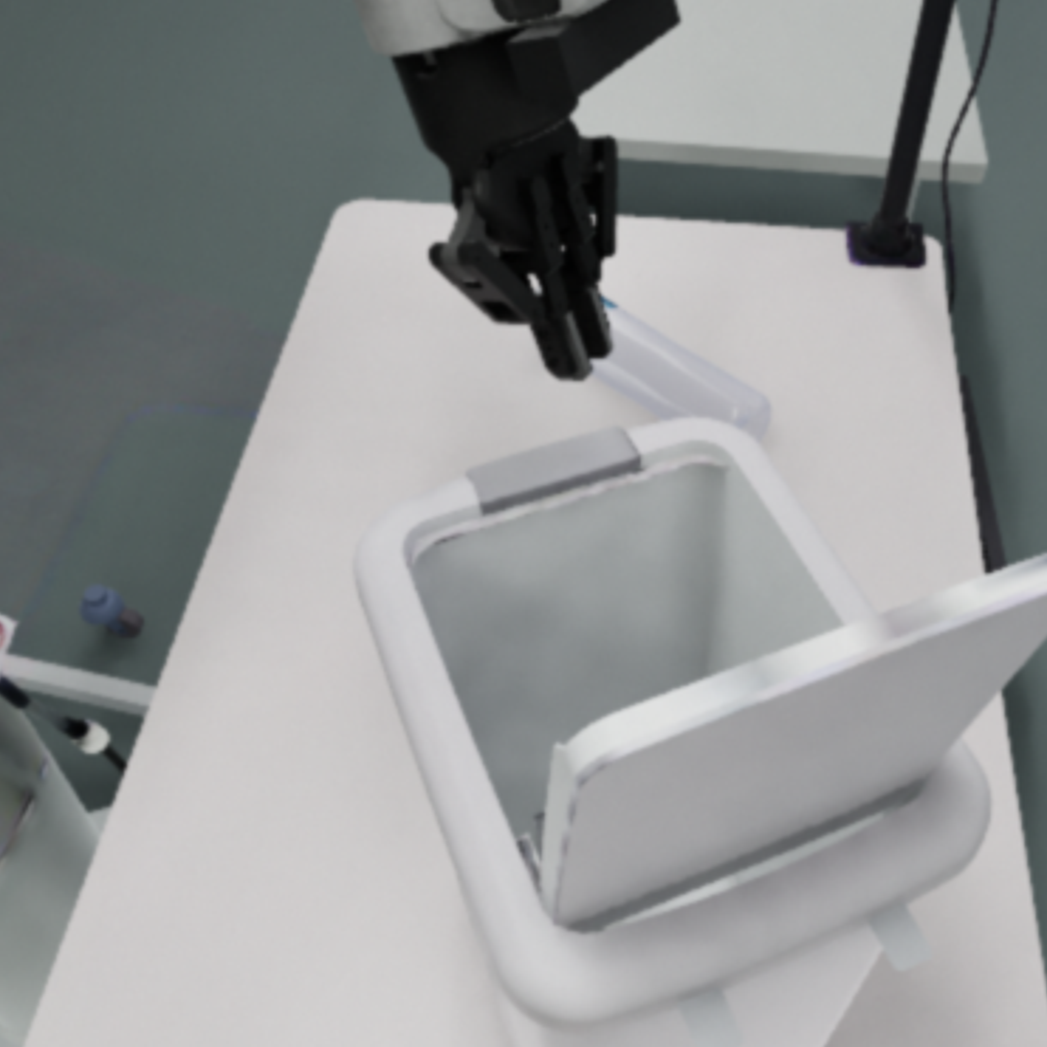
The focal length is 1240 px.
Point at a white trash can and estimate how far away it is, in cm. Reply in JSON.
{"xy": [746, 740], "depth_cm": 32.6}
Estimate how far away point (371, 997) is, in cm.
73.4
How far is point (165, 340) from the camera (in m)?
2.201
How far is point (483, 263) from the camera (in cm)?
54.6
